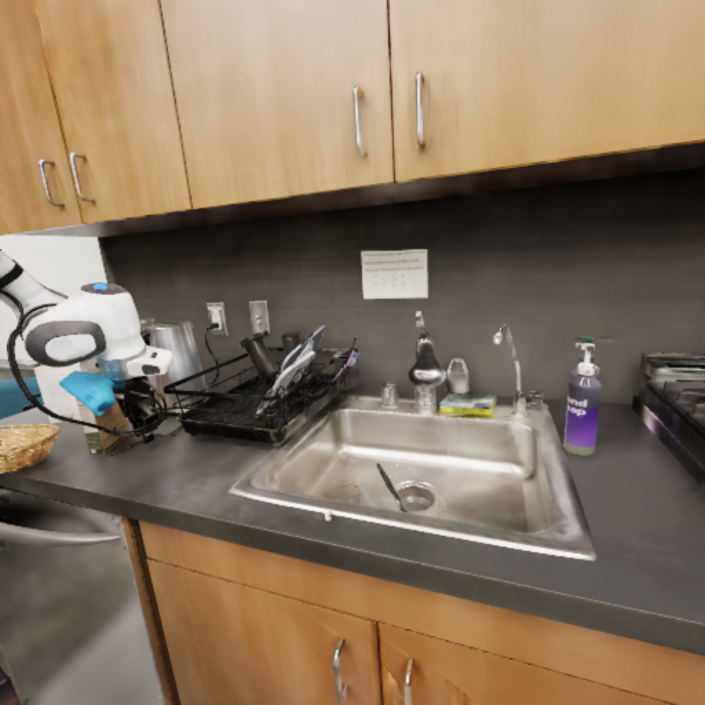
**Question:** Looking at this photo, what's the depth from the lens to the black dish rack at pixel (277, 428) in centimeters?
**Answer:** 77.0 centimeters.

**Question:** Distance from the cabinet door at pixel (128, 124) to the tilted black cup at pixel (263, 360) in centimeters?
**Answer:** 62.1 centimeters.

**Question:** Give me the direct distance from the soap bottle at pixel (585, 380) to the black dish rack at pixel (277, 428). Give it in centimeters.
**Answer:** 58.2 centimeters.

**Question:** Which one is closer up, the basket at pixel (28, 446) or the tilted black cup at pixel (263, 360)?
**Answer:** The basket.

